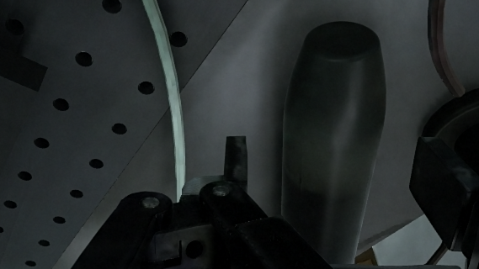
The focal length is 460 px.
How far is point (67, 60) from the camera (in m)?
0.172
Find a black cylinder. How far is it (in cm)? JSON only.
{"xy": [340, 162], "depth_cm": 17.7}
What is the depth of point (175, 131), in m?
0.191
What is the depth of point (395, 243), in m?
1.413
